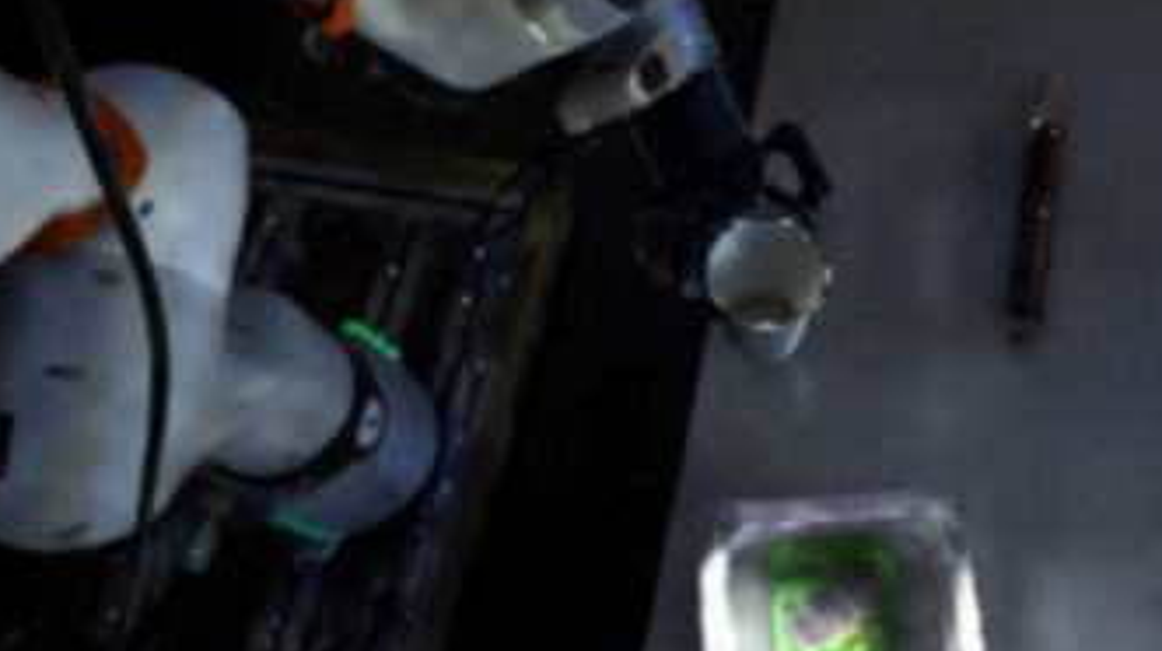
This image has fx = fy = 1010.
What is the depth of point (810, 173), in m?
0.73
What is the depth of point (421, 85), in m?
0.60
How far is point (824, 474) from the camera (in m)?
0.80
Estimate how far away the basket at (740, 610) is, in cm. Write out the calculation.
Real span ≈ 18.4 cm
Opposite edges: (700, 622), (975, 603)
Span in the image = sqrt((975 - 700)^2 + (622 - 603)^2) = 276 px
Distance from the camera = focal length * real span / span in the image = 1010 * 18.4 / 276 = 67.3 cm
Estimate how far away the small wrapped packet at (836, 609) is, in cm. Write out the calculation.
Real span ≈ 7.4 cm
Opposite edges: (792, 640), (879, 581)
Span in the image = sqrt((879 - 792)^2 + (640 - 581)^2) = 105 px
Distance from the camera = focal length * real span / span in the image = 1010 * 7.4 / 105 = 71.2 cm
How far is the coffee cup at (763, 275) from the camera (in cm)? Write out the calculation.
Real span ≈ 9.7 cm
Opposite edges: (728, 338), (793, 224)
Span in the image = sqrt((793 - 728)^2 + (338 - 224)^2) = 131 px
Distance from the camera = focal length * real span / span in the image = 1010 * 9.7 / 131 = 74.8 cm
